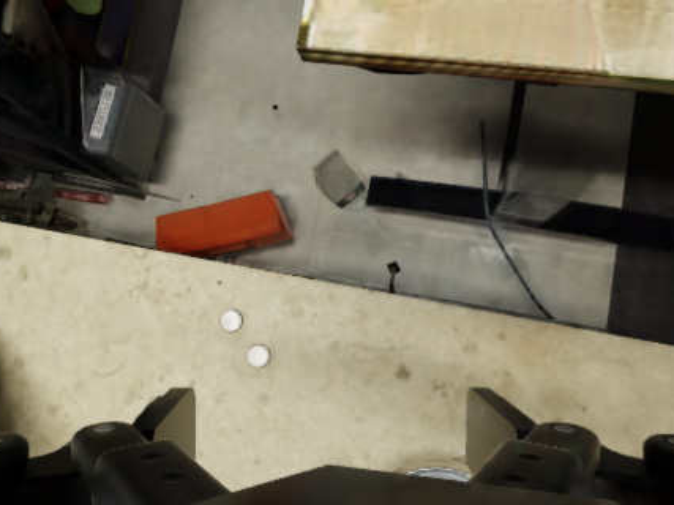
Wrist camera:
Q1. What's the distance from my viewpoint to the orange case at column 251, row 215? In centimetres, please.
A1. 126

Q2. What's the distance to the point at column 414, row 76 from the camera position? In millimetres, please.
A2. 1335

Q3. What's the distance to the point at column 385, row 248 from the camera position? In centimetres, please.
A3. 129

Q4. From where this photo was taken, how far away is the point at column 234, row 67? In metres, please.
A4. 1.40

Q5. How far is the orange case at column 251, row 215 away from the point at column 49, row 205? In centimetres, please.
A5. 59

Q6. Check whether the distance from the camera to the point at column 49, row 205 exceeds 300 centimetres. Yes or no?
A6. no

